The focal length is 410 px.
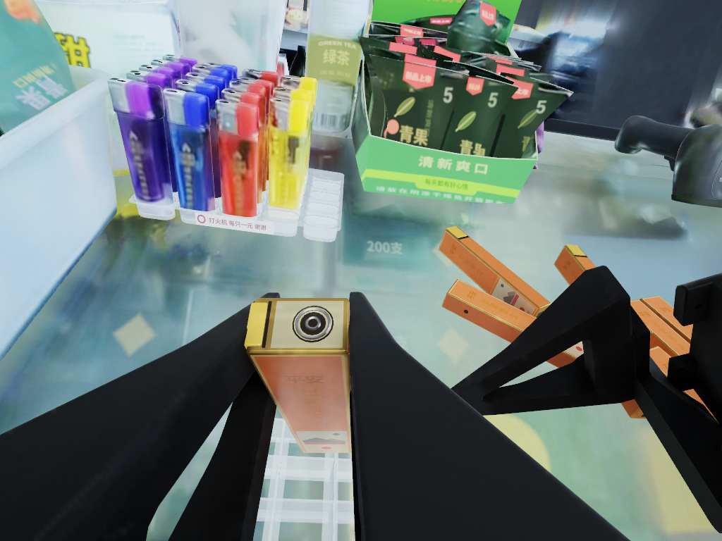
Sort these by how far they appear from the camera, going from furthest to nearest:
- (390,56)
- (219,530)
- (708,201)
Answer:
(708,201)
(390,56)
(219,530)

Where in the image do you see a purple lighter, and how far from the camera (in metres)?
[140,144], 0.227 metres

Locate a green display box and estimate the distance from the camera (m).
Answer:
[492,175], 0.334 m

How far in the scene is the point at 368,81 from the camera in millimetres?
407

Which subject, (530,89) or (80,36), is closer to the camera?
(80,36)

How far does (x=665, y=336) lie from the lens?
9.13 inches

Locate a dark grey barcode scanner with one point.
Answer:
[700, 153]

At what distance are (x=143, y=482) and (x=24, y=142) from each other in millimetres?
170

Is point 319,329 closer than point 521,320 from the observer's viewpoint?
Yes

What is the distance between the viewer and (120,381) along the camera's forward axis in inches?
2.00

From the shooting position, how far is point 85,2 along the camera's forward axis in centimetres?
22.8

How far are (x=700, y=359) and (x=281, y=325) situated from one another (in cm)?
16.5

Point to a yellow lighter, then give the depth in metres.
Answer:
[287, 163], 0.252 metres

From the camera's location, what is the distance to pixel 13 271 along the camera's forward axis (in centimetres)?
16.5

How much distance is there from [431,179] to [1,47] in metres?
0.262

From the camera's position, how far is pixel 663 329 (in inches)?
9.32

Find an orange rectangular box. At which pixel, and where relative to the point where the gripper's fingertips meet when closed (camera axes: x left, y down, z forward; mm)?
(304, 352), offset (-1, 3, -32)

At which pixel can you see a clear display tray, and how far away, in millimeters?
[323, 197], 298 millimeters

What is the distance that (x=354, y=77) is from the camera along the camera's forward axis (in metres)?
0.397

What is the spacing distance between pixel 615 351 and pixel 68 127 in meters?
0.254

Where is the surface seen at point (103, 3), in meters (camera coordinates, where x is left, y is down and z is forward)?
(0.144, -0.149, 0.227)

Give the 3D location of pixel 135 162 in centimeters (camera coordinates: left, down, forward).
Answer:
(12.9, -6.2, 23.3)

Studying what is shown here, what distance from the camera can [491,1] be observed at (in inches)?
14.50
